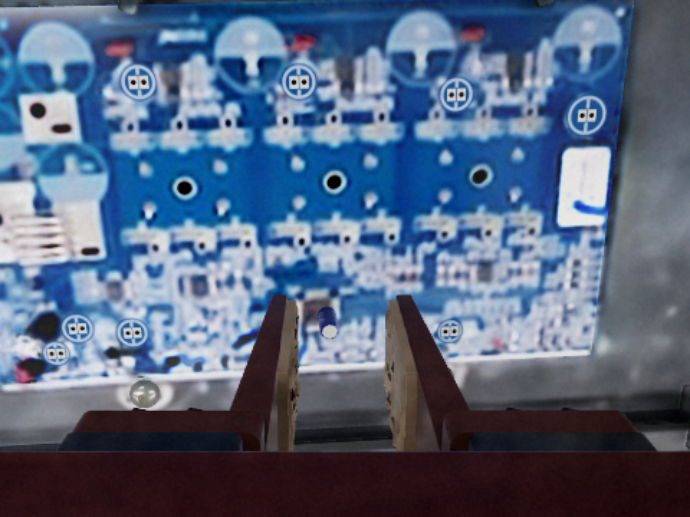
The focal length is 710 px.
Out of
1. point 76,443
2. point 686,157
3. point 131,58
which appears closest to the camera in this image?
point 76,443

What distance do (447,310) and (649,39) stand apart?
0.083 metres

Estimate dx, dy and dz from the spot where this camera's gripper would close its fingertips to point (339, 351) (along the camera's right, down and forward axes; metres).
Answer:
(-0.001, 0.005, 0.026)

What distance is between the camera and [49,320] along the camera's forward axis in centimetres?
18.4

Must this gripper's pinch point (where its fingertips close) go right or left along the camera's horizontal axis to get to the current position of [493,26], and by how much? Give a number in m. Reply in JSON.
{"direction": "right", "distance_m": 0.036}

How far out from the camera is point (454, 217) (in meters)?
0.185

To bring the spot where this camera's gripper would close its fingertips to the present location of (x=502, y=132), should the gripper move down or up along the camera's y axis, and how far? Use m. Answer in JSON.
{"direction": "up", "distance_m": 0.051}

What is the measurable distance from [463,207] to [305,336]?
0.054 m

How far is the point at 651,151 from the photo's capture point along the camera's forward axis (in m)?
0.185

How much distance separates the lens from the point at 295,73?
168 mm

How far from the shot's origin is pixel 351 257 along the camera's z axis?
0.609 ft

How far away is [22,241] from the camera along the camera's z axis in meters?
0.176

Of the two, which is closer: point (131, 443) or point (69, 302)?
point (131, 443)

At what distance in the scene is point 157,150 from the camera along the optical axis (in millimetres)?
171

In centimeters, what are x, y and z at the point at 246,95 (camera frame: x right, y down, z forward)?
(-2.3, -3.9, 16.9)

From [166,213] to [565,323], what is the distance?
4.38 inches

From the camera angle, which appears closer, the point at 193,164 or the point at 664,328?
the point at 193,164

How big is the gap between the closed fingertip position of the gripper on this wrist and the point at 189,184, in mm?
54

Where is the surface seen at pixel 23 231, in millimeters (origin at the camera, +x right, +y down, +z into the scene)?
(-80, -7, 175)

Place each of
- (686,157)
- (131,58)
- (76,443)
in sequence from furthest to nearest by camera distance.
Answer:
1. (686,157)
2. (131,58)
3. (76,443)

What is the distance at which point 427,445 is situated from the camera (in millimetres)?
116

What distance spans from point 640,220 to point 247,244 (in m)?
0.104

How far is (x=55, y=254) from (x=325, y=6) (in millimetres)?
90

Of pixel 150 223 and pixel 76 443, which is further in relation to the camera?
pixel 150 223

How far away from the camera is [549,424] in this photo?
0.097 m

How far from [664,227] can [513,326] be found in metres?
0.048

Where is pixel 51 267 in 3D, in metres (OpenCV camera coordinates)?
(-0.074, 0.002, 0.179)
